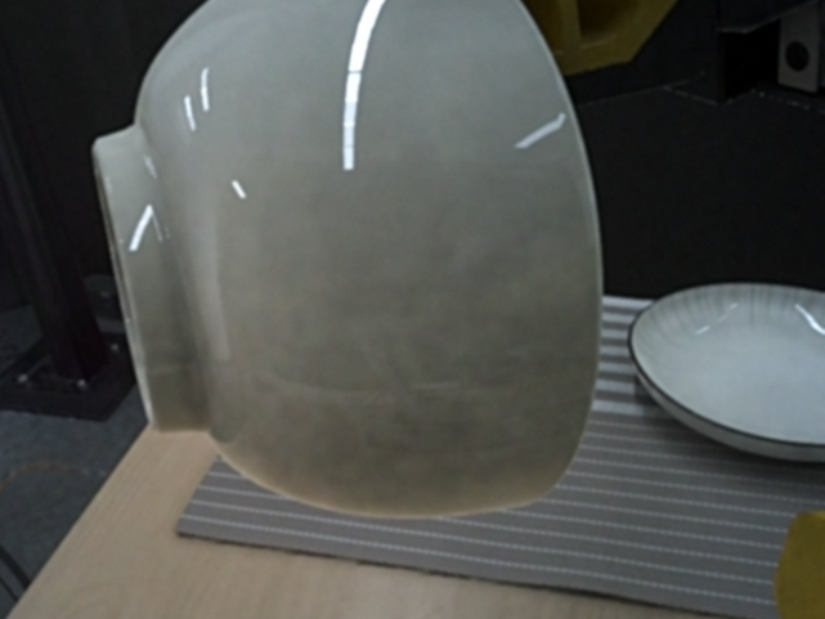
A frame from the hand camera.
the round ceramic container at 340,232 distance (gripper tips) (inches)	1.9
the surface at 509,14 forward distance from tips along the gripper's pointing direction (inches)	2.3
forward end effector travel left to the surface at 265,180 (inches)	1.8
